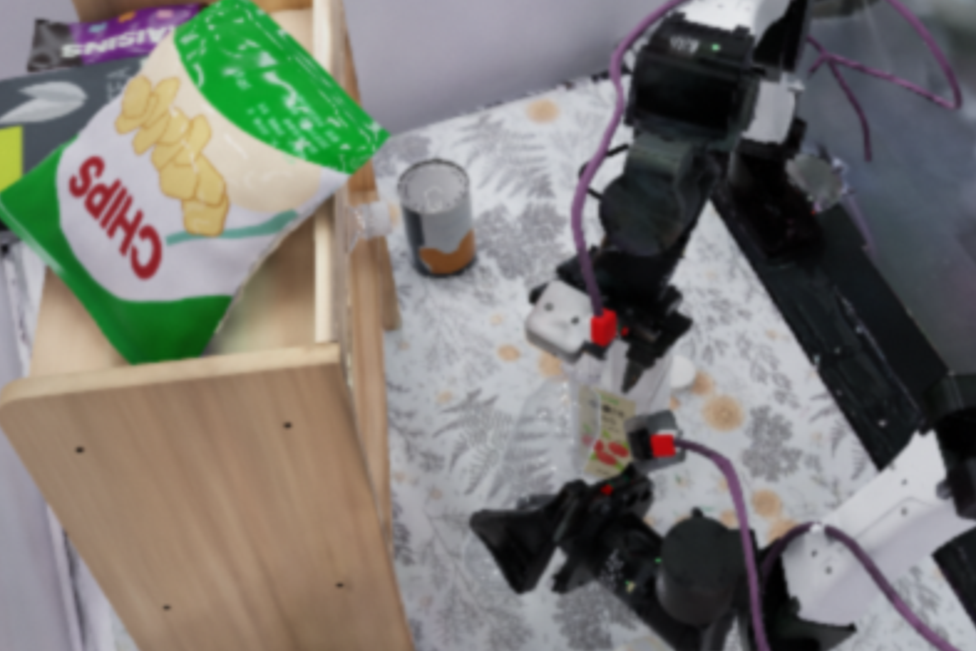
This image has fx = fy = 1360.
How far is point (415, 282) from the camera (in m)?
1.448
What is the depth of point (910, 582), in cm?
122.9
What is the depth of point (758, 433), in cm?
132.9
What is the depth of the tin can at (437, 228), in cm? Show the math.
Actual size: about 13.2 cm
Edge pixels: (430, 159), (443, 280)
Apparent size = sqrt((443 - 430)^2 + (280 - 159)^2) = 122 px
Distance = focal length * actual size / apparent size = 1360 * 13.2 / 122 = 147.1 cm
